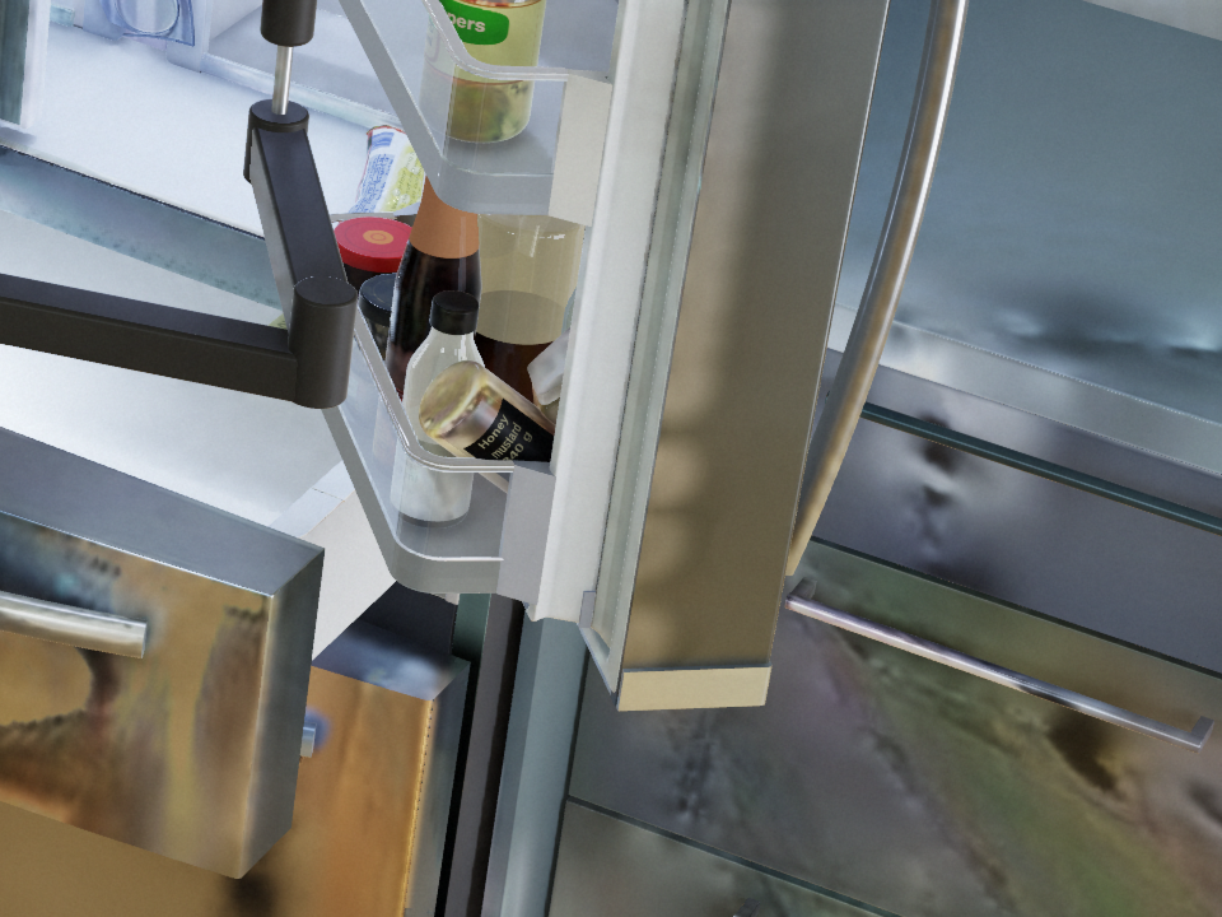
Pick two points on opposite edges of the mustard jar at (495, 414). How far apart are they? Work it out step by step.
True size ≈ 5.4 cm
Opposite edges: (464, 457), (514, 389)
Apparent size = √((514 − 464)² + (457 − 389)²) = 84 px
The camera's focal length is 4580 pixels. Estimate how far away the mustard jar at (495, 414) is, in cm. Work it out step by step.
Depth = focal length × true size ÷ apparent size = 4580 × 5.4 ÷ 84 = 294.4 cm
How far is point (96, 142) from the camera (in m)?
3.514
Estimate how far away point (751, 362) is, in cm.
284.5
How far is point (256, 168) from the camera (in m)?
2.523
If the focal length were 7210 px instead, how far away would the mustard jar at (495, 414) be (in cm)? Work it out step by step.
Depth = focal length × true size ÷ apparent size = 7210 × 5.4 ÷ 84 = 463.5 cm
